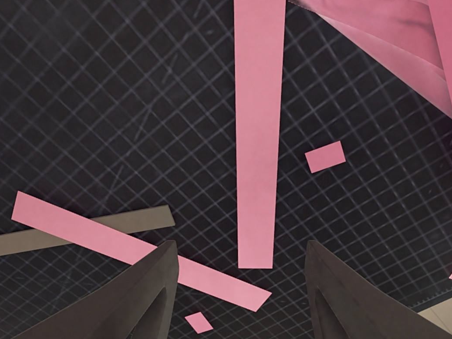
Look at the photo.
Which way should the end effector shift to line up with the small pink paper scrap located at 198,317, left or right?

left

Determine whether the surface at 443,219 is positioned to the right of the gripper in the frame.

yes

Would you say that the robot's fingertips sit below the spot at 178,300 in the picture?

no

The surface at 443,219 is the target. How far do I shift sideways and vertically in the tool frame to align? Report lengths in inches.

right 4.4, down 0.9

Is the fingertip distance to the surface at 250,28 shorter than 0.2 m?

yes

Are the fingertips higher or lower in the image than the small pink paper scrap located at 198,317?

higher

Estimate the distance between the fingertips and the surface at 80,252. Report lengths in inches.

4.8

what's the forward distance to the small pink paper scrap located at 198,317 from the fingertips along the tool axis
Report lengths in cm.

5.0

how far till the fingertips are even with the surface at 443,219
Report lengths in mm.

51

